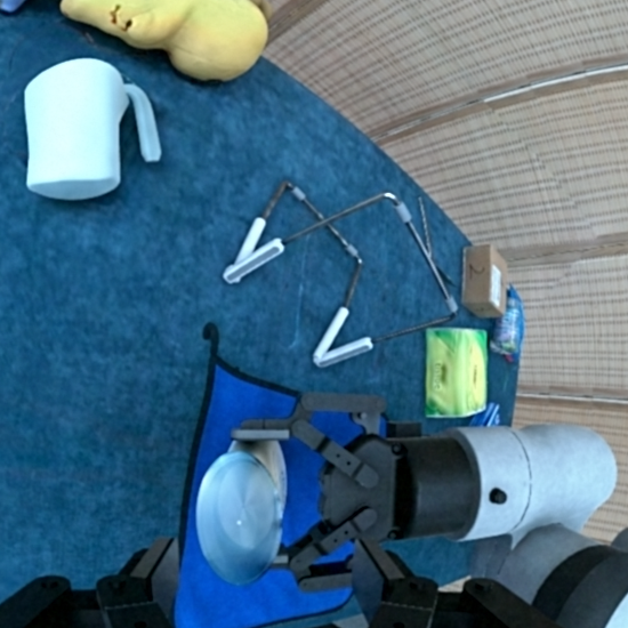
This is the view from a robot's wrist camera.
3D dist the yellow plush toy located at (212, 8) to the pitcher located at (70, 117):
0.190 metres
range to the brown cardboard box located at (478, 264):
0.720 metres
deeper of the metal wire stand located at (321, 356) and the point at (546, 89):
The point at (546, 89)
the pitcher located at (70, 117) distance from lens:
0.224 metres
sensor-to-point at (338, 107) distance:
1.219 metres
